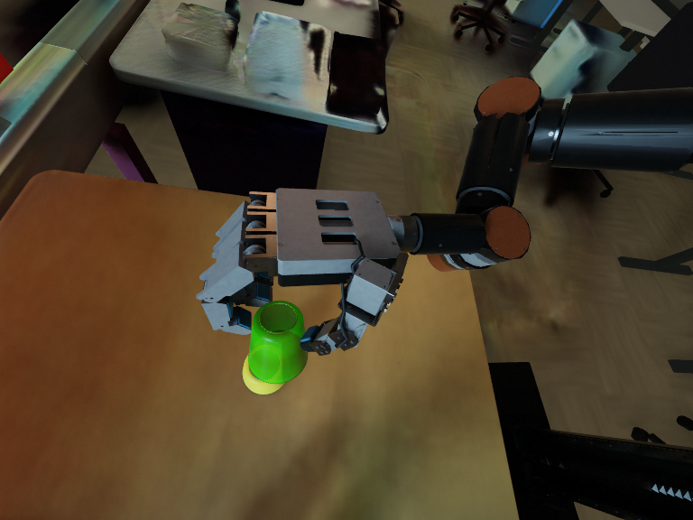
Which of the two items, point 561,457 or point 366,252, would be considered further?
point 561,457

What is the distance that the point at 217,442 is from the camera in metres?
0.407

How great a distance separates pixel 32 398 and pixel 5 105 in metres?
0.552

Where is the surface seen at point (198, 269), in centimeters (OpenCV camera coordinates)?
(-28.1, 1.8, 51.3)

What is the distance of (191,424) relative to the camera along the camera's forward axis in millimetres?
410

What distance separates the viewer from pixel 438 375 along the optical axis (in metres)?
0.526

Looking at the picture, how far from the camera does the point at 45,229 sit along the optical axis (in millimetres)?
485

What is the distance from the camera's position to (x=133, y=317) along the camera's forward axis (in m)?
0.455

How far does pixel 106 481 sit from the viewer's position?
0.364 meters

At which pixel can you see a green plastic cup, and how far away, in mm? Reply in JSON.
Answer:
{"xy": [283, 347], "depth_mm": 298}

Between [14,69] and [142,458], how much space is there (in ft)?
2.628

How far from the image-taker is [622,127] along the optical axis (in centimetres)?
36.8

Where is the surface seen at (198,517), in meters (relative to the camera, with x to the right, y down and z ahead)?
(-0.200, 0.350, 0.368)

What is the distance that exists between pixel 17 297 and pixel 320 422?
0.525 m

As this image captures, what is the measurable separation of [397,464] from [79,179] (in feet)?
2.615

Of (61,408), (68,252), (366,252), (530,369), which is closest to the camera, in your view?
(366,252)

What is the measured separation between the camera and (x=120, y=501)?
14.11 inches

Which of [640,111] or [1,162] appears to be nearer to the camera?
[640,111]
